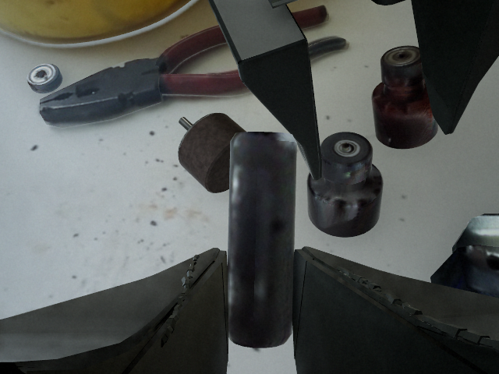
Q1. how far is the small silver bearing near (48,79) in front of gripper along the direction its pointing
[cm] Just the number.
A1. 24.0

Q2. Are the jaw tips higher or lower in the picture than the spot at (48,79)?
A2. Lower.

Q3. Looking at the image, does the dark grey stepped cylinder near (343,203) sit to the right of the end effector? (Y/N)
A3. Y.

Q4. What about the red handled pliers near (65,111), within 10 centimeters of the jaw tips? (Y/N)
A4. N.

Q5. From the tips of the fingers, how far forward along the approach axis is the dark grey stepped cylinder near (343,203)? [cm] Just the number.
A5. 12.2

